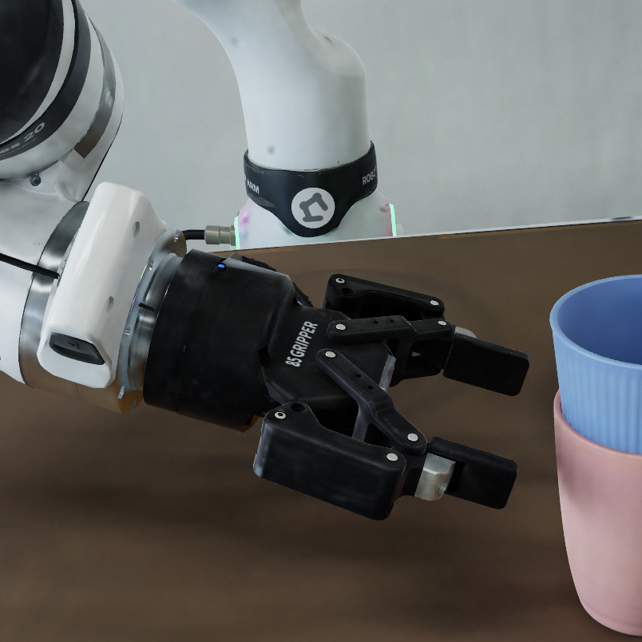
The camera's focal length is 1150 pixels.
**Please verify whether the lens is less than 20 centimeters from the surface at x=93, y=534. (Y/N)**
N.

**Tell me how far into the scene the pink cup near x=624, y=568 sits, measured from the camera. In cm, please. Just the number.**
47.8

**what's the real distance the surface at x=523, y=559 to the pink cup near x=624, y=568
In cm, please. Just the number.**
8.3

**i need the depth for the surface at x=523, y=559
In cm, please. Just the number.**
55.6

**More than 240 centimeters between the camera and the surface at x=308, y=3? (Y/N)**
N.

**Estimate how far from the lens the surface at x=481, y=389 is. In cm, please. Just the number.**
70.0

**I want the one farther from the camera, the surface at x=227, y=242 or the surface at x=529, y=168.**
surface at x=529, y=168

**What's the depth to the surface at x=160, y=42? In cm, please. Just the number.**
145.4

